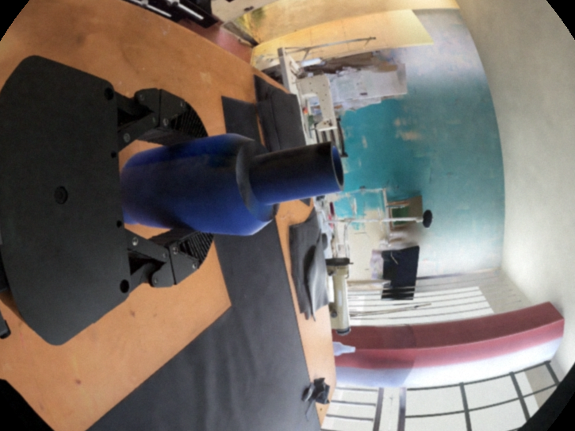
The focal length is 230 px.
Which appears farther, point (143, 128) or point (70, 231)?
point (143, 128)

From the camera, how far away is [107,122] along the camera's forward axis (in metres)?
0.058

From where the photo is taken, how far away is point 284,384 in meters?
0.533

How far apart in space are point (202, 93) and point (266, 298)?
454 mm

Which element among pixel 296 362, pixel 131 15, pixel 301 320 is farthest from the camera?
pixel 301 320

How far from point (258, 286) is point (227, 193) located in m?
0.408

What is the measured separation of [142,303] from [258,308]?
0.285 m

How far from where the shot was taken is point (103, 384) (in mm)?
154

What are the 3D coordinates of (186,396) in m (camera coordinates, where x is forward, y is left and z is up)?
(0.256, 0.154, -0.277)

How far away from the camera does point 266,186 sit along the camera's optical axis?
0.407 ft

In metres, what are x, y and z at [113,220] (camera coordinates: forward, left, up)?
(0.064, 0.060, -0.002)

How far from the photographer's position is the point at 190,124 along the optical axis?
0.475ft

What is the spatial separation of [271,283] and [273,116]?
1.471 feet

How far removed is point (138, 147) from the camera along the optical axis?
0.828 feet

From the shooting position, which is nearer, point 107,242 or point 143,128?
point 107,242

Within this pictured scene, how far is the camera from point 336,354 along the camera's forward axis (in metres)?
1.147

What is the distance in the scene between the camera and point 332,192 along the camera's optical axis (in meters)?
0.120

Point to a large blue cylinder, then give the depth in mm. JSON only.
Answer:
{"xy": [218, 177], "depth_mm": 117}
